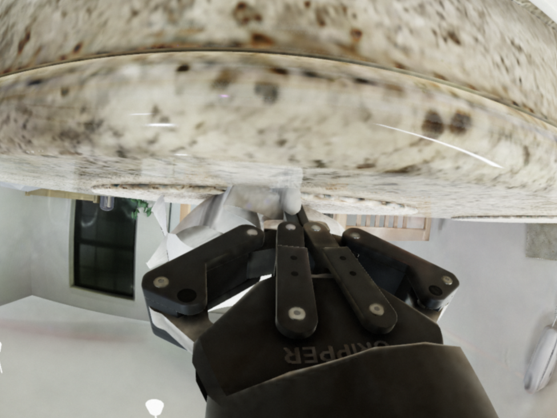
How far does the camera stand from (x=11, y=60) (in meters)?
0.070

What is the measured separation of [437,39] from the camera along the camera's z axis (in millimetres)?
87

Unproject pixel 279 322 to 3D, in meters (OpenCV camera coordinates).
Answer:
(0.001, 0.031, 0.074)

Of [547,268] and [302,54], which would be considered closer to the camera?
[302,54]

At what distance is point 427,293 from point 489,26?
0.421 feet

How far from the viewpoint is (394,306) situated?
91 mm

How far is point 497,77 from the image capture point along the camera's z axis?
0.090m

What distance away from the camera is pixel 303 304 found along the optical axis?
0.081 metres

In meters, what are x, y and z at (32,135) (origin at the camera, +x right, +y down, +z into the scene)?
(-0.080, -0.024, 0.065)

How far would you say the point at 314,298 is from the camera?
0.084 meters

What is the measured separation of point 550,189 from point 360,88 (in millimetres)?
108

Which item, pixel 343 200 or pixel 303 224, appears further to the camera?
pixel 343 200

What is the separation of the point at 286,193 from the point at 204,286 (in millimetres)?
74

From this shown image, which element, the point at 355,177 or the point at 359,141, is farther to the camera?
the point at 355,177

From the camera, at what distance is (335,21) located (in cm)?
8.3

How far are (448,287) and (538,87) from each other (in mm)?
113

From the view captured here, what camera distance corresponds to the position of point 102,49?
0.075 m
